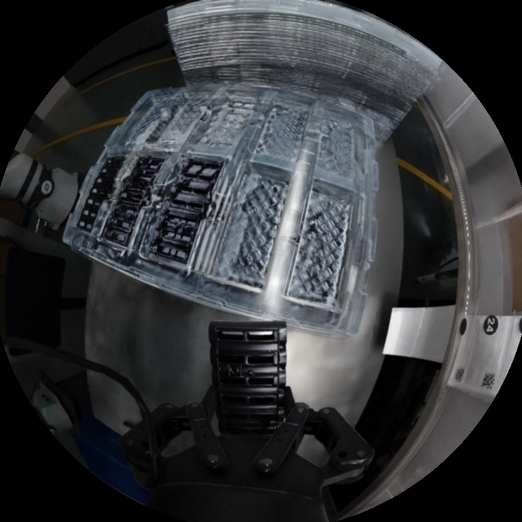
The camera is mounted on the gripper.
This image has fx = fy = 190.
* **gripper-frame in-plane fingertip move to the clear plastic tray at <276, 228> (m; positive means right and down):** 0.03, -0.18
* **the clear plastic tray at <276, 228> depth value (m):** 0.24
